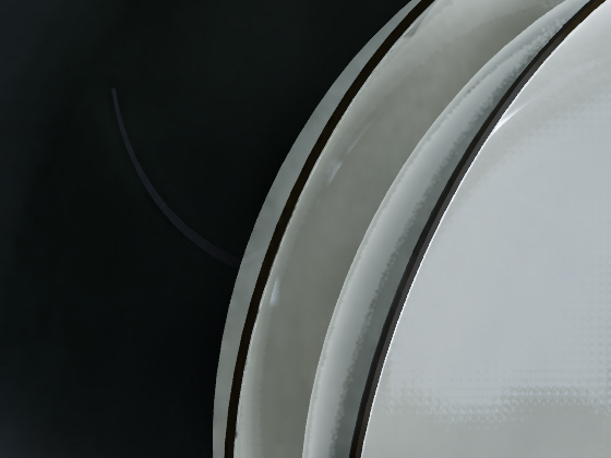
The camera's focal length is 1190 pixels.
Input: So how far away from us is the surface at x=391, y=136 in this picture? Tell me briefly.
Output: It's roughly 0.264 m from the lens.
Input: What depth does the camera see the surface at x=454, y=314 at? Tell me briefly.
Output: Maybe 0.249 m.
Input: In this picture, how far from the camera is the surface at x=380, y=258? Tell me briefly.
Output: Roughly 0.198 m from the viewpoint.
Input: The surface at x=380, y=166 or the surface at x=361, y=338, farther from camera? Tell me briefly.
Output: The surface at x=380, y=166 is further.
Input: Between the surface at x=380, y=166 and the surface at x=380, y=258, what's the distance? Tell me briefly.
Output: 0.069 m
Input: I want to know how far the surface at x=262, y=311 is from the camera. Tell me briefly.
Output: About 0.245 m.
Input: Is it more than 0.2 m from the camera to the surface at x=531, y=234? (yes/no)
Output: yes
